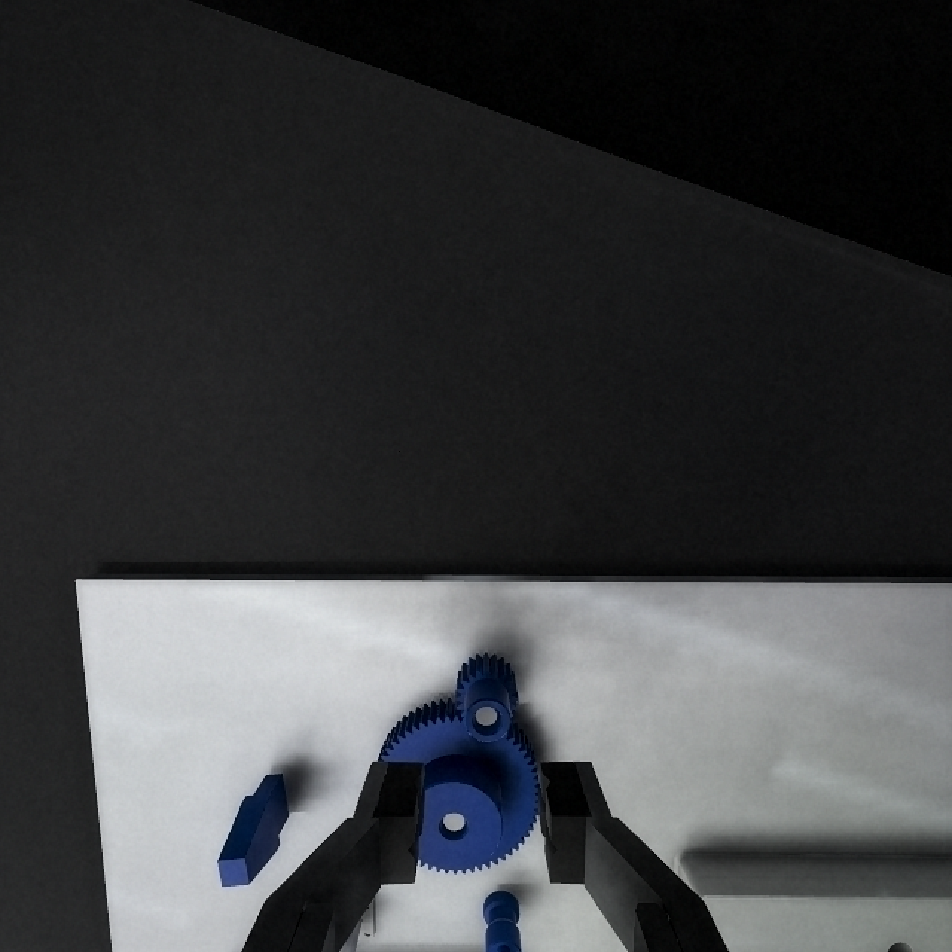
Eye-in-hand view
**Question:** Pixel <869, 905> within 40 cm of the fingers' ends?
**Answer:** Yes

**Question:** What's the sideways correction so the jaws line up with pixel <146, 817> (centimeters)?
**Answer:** 13.3 cm to the left

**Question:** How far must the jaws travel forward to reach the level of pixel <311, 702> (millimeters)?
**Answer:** Approximately 34 mm

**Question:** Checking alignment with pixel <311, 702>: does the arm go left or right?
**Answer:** Left

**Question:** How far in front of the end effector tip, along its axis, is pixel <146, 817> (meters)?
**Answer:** Approximately 0.034 m

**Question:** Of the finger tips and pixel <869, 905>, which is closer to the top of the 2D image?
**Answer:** The finger tips

